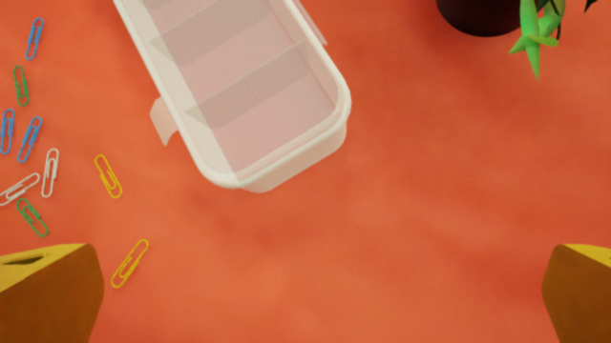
* **distance camera to the blue paper clip at (40, 29):** 13.5 inches.
* **lens-to-clear compartment box at (273, 85) distance:** 9.1 inches.
* **additional distance point (538, 6) beyond point (24, 258):** 2.0 inches.
* **nearer item, point (27, 341) vs point (552, 319):** Point (27, 341).
* **farther of point (562, 332) and point (18, 155):** Point (18, 155).
